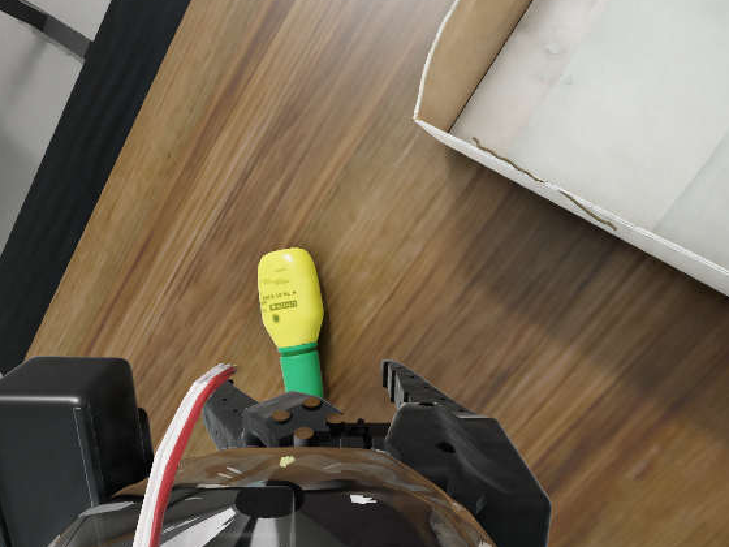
Robot, is point (x=401, y=309) under 40 millimeters from your finger tips?

no

How far is the yellow bottle at (x=284, y=284) in front of your fingers, counting only the gripper's forward direction (millimetres)?

about 63 millimeters

Fingertips: closer than 300 millimeters to point (x=346, y=12)?

yes

What is point (x=419, y=130)'s position relative to the fingertips, in the tool frame (millimetres)?

right: 44 millimeters, up: 106 millimeters, forward: 75 millimeters

The yellow bottle at (x=284, y=284): does the gripper go up or down in its camera picture to point straight at it?

up

Lateral offset direction of the yellow bottle at (x=284, y=284) relative to the TCP: left or right?

left

